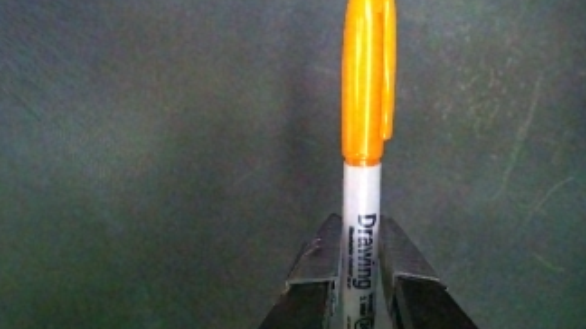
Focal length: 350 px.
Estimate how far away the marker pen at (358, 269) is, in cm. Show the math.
True size ≈ 1.2 cm
Edges: (342, 269), (377, 270)
Apparent size = √((377 − 342)² + (270 − 269)²) = 35 px
Distance = focal length × true size ÷ apparent size = 350 × 1.2 ÷ 35 = 12.0 cm
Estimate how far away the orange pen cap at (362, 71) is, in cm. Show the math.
True size ≈ 1.5 cm
Edges: (341, 71), (394, 71)
Apparent size = 394 − 341 = 53 px
Distance = focal length × true size ÷ apparent size = 350 × 1.5 ÷ 53 = 9.9 cm
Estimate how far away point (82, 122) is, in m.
0.196
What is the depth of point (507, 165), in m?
0.200
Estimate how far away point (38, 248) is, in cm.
21.6
